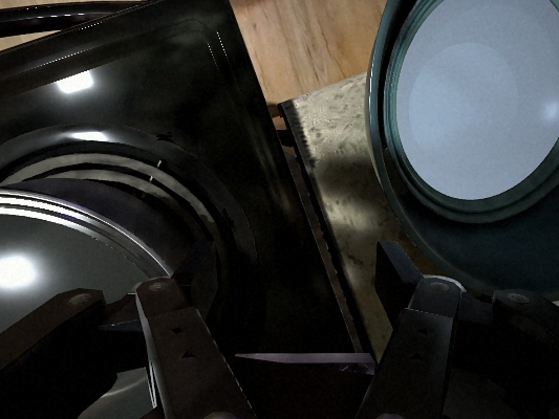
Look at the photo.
Prompt: Which would the camera see as farther away: the dark pan @ <168, 249> or point <283, 87>?
[A] point <283, 87>
[B] the dark pan @ <168, 249>
Response: [A]

Prompt: Is point <300, 112> nearer the camera than point <167, 177> is?
[A] Yes
[B] No
Response: [B]

Prompt: How far into the scene is point <9, 9>, counting from the camera?
[A] 11.9 in
[B] 17.8 in
[C] 26.6 in
Response: [A]

Prompt: Q: distance between point <167, 177> and point <9, 9>?
[A] 7.6 in
[B] 3.5 in
[C] 2.3 in
[D] 5.1 in
Response: [A]

Prompt: Does point <476, 227> sit beyond the 10 in mark from the camera?
[A] Yes
[B] No
Response: [A]

Prompt: What depth does the camera see point <135, 140> at?
[A] 7.6 in
[B] 10.7 in
Response: [B]

Prompt: In three-dimensional space, how far apart are point <135, 140> and the dark pan @ <168, 249>?
[A] 2.3 in
[B] 3.7 in
Response: [B]

Prompt: Give the depth of point <277, 250> relative to the camera.
[A] 30.9 in
[B] 12.3 in
[C] 19.5 in
[D] 49.0 in
Response: [B]

